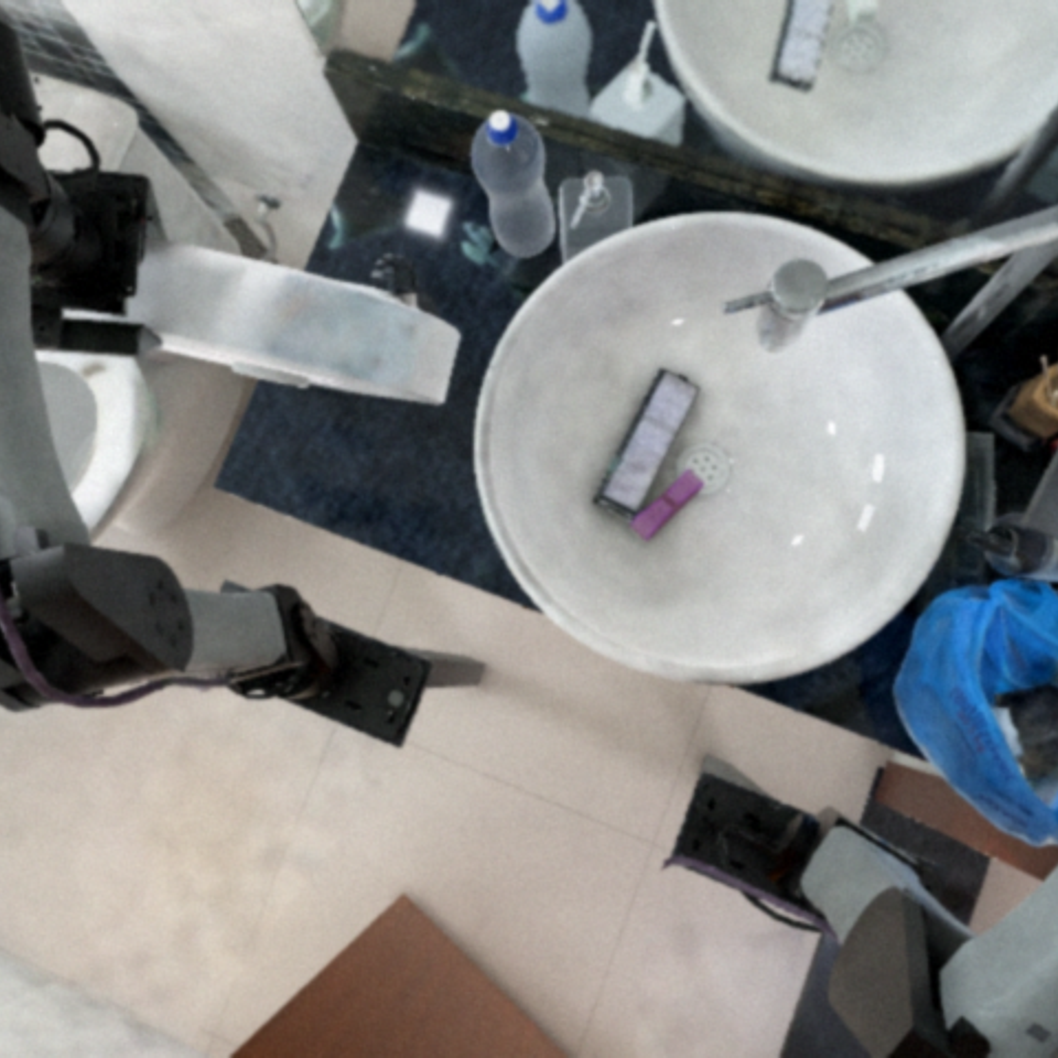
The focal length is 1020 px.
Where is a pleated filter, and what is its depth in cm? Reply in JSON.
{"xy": [668, 391], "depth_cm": 99.3}
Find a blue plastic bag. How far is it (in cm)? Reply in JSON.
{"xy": [951, 635], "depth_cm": 83.0}
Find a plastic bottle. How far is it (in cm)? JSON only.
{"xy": [525, 225], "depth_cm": 99.8}
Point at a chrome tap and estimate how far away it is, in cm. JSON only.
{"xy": [1041, 228], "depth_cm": 66.0}
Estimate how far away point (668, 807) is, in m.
1.766
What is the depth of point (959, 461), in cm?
86.1
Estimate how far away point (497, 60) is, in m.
0.879
